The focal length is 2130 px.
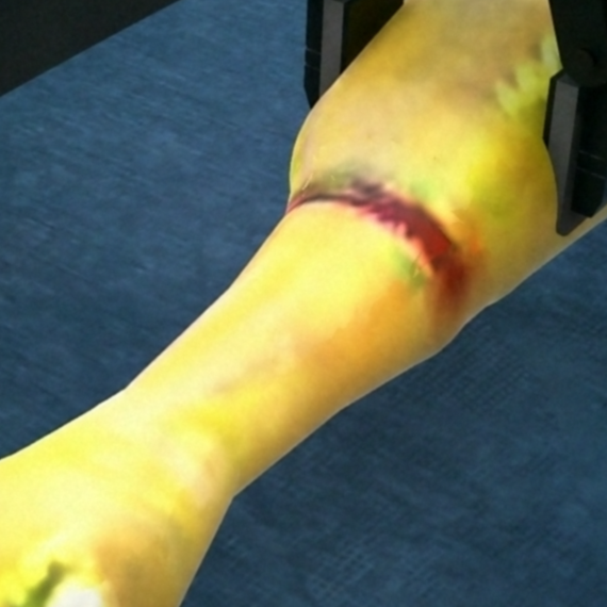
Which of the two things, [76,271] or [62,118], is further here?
[62,118]

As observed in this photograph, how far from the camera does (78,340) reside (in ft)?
1.741

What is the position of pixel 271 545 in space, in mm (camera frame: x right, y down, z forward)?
(-7, 54, 472)

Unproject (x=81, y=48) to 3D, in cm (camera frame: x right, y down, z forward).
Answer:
(-8.9, -10.3, 85.8)

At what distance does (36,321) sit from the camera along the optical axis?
21.12 inches

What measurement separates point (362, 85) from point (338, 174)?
22 millimetres

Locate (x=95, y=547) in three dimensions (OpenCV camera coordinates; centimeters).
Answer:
(-3.4, 3.9, 34.3)

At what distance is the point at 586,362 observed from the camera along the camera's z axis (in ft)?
1.750

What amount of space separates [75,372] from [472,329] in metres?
0.102

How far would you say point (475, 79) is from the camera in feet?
1.428

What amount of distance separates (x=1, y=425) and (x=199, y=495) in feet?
0.470

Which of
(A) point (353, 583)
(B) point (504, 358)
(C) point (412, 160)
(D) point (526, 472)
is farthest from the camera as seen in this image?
(B) point (504, 358)

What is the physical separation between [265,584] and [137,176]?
0.168 m

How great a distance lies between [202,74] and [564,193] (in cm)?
22.3

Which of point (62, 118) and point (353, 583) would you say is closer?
point (353, 583)

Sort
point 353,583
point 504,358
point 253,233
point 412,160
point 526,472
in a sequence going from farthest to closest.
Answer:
point 253,233 > point 504,358 > point 526,472 > point 353,583 > point 412,160

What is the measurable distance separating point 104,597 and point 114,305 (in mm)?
207

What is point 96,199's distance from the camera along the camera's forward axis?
0.583 meters

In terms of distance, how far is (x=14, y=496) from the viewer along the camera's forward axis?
0.347 meters

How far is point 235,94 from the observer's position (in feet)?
2.075

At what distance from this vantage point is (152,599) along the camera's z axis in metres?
0.350

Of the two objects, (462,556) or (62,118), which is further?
(62,118)

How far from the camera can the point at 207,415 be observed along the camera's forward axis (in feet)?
1.243
